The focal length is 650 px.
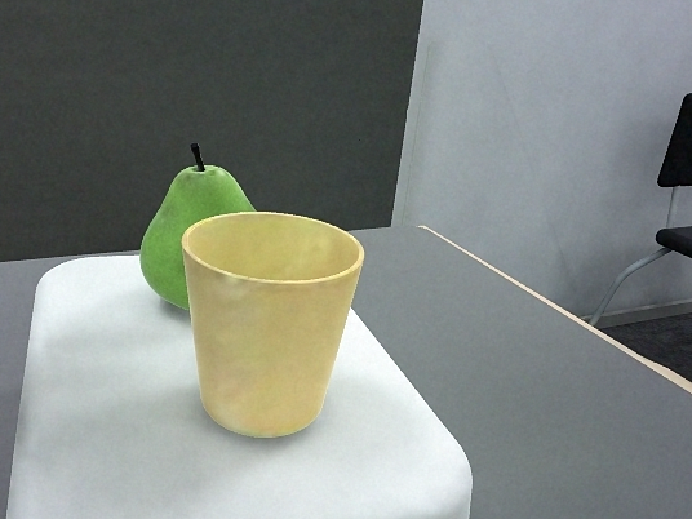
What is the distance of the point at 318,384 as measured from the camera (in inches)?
10.55

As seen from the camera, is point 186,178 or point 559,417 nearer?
point 186,178

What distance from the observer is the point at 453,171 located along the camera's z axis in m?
1.831

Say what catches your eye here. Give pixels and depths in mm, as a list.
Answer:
- yellow cup (256, 298): 233 mm

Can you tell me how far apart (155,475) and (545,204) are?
194.3cm

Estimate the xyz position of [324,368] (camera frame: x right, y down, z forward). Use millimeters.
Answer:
(-9, 45, 266)

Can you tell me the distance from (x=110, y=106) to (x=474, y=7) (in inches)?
45.23

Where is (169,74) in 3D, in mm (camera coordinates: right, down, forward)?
(-223, -234, 805)

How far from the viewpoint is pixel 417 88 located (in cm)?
167.2

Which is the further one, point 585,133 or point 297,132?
point 585,133

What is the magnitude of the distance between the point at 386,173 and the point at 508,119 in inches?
36.93

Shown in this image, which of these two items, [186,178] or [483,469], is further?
[483,469]

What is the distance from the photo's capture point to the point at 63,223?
2.665 ft

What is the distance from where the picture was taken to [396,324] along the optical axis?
585 mm

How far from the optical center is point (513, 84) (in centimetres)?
180.5

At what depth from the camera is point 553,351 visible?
0.574 metres

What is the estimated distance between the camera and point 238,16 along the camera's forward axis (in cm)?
81.9

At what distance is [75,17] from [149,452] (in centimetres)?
63.7
